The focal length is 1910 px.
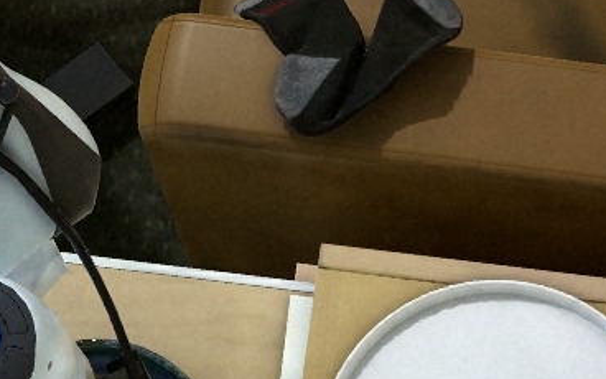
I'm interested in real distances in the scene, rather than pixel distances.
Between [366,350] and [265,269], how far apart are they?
21.58 inches

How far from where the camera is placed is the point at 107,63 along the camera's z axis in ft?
7.151

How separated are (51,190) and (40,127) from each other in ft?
0.127

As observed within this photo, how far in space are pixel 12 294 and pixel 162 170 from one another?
58.4 centimetres

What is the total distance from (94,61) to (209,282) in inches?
29.84

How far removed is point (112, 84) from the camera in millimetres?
2172

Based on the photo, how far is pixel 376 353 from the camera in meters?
1.409

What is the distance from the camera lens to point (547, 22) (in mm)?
1758

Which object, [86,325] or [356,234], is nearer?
[86,325]

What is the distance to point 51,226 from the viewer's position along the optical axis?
43.95 inches

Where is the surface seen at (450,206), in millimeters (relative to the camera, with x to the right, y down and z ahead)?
(124, 15, 1600)

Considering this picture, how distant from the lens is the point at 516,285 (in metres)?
1.406

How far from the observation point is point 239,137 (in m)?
1.500

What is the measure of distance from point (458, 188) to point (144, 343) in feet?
0.933

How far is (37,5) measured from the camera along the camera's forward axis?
2.272 metres

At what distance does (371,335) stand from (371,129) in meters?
0.181

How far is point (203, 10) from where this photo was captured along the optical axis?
1.804 m

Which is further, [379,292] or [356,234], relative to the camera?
[356,234]

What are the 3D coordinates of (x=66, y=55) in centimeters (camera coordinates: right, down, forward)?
(-27.7, -15.8, 225.5)

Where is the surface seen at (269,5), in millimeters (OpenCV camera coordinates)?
(-27, -148, 1545)
